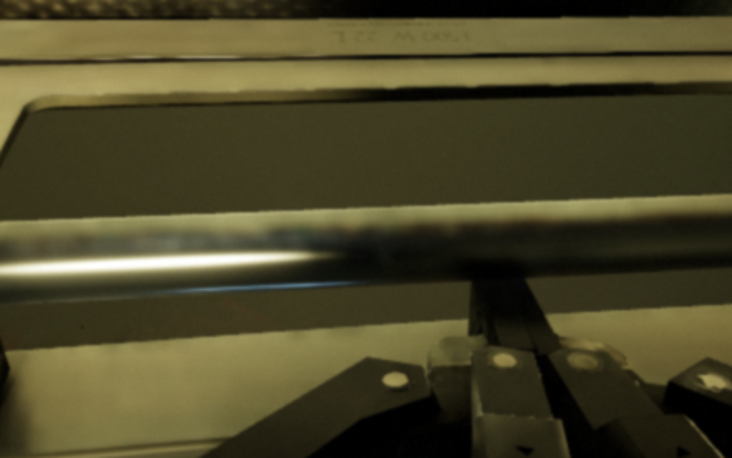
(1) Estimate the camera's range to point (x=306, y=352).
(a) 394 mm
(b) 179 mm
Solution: b
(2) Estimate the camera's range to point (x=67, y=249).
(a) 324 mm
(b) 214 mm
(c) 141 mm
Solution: c
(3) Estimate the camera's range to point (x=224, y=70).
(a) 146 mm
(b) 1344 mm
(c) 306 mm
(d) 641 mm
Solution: c
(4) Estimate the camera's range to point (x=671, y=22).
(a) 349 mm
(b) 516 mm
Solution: a
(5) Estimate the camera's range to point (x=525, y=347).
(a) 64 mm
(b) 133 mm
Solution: b
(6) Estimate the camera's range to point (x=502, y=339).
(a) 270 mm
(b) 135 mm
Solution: b
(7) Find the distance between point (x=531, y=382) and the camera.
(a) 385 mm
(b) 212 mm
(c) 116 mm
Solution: c
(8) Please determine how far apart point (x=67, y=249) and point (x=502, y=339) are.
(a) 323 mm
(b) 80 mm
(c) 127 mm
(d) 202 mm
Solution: b
